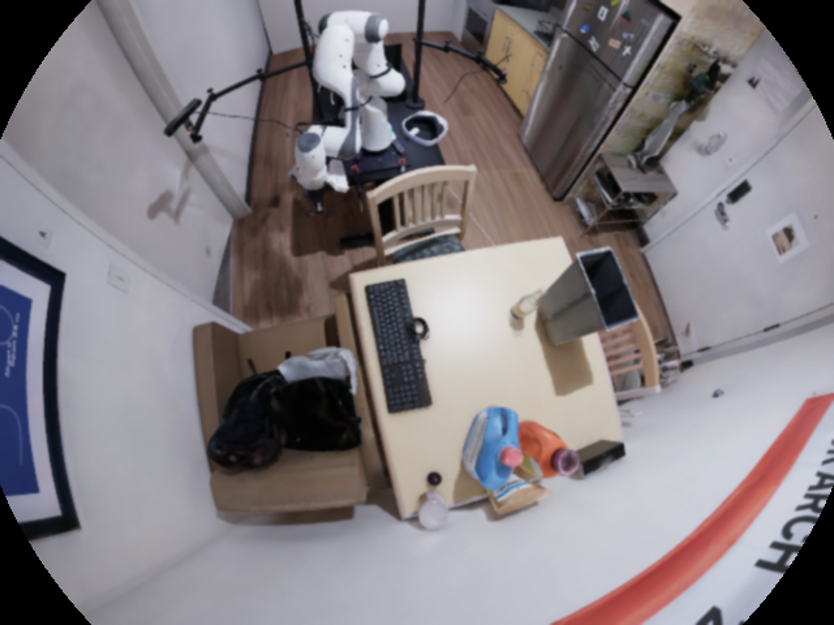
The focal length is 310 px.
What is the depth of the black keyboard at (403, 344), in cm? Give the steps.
Real span ≈ 44.2 cm
Endpoints: (391, 281), (415, 408)
Span in the image = √((415 - 391)² + (408 - 281)²) = 129 px
Distance = focal length × real span / span in the image = 310 × 44.2 / 129 = 106.2 cm
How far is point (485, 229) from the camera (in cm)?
208.4
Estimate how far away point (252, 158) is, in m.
2.166
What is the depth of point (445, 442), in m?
0.960
